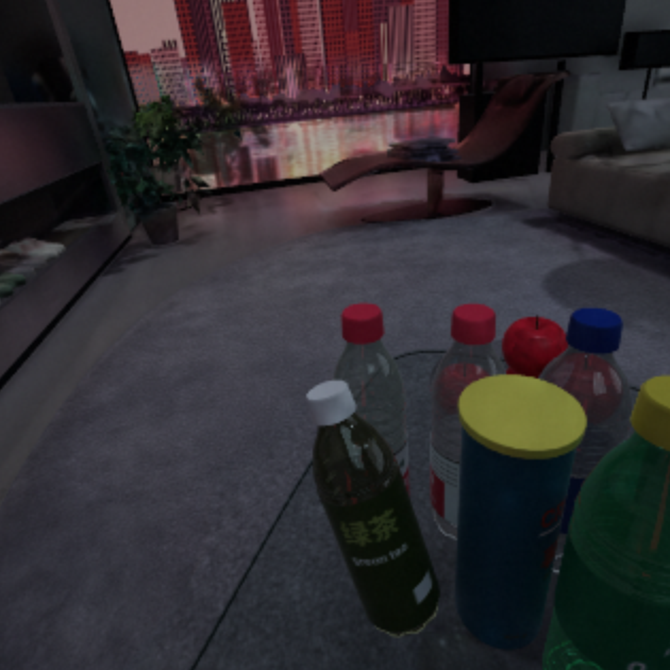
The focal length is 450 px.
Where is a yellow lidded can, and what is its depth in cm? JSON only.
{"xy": [522, 496], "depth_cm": 25.8}
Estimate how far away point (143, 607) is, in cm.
77.3
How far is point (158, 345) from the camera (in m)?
1.620
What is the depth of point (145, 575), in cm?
82.5
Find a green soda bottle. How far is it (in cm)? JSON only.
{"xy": [634, 554], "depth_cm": 20.5}
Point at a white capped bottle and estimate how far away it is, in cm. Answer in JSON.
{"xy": [383, 581], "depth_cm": 31.7}
